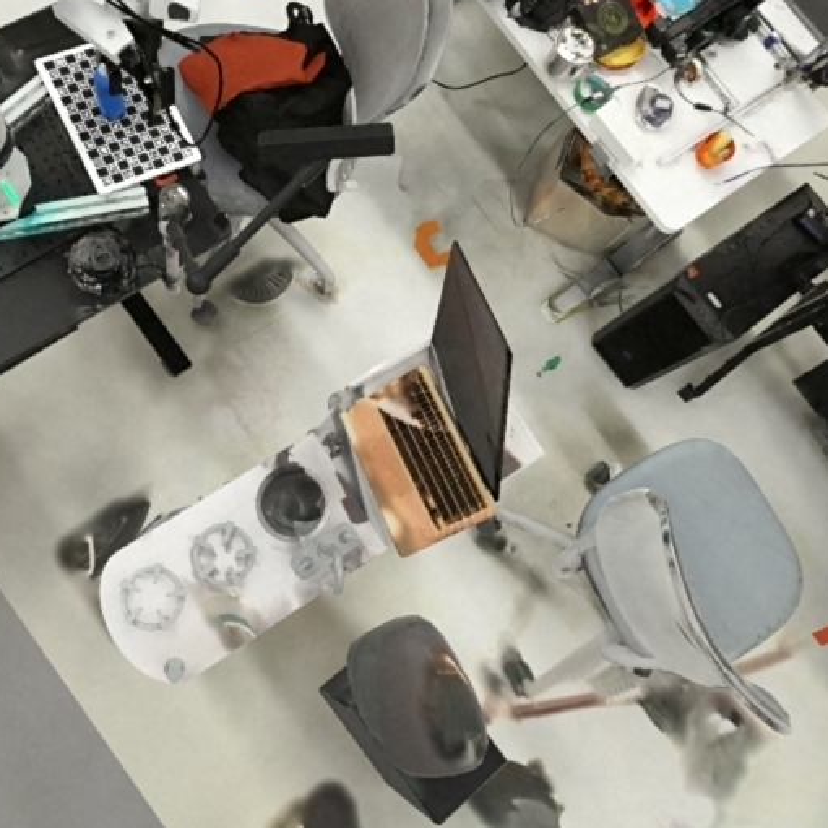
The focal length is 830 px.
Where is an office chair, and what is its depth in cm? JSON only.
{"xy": [702, 578], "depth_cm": 190.4}
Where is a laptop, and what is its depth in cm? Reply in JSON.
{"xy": [396, 424], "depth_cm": 149.3}
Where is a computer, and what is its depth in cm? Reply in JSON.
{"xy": [731, 289], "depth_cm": 208.2}
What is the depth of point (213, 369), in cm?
234.7
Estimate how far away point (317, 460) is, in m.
1.85
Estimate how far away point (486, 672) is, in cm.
225.2
